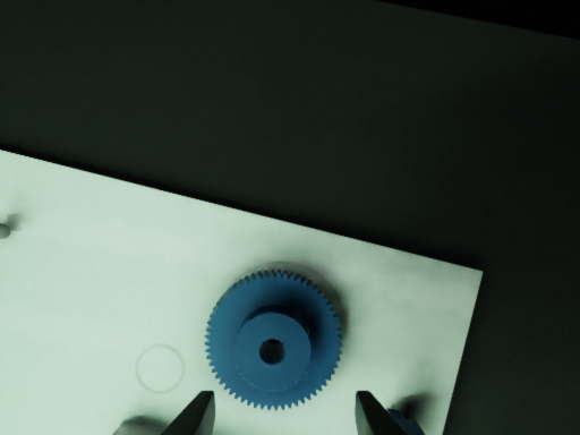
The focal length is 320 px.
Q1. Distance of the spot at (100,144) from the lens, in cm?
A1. The spot at (100,144) lies at roughly 15.9 centimetres from the camera.

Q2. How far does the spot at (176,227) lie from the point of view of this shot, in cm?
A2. In this image, the depth of the spot at (176,227) is roughly 15.2 centimetres.

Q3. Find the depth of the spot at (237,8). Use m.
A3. The spot at (237,8) lies at roughly 0.159 metres from the camera.

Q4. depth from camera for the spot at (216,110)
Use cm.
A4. Looking through the camera, the spot at (216,110) is about 15.9 centimetres away.

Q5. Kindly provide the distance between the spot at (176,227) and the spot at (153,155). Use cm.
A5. The estimated distance from the spot at (153,155) to the spot at (176,227) is 3.9 centimetres.

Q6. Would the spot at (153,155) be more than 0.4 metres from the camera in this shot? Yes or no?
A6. No.

